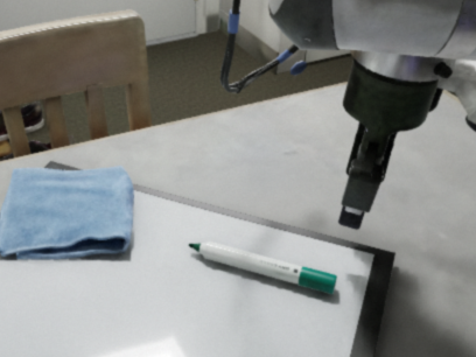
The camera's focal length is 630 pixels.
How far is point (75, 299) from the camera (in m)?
0.625
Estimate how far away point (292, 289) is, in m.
0.631
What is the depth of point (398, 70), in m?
0.510
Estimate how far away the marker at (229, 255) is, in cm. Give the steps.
Real size ≈ 11.9 cm
Edge pixels: (189, 244), (299, 275)
Size in the image = sqrt((299 - 189)^2 + (275 - 244)^2) = 114 px
Distance from the camera = focal length * real size / size in the image = 630 * 11.9 / 114 = 65.8 cm
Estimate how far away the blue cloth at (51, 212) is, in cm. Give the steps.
Real size ≈ 15.3 cm
Edge pixels: (0, 214), (132, 211)
Size in the image = sqrt((132 - 0)^2 + (214 - 211)^2) = 132 px
Distance from the camera = focal length * real size / size in the image = 630 * 15.3 / 132 = 73.0 cm
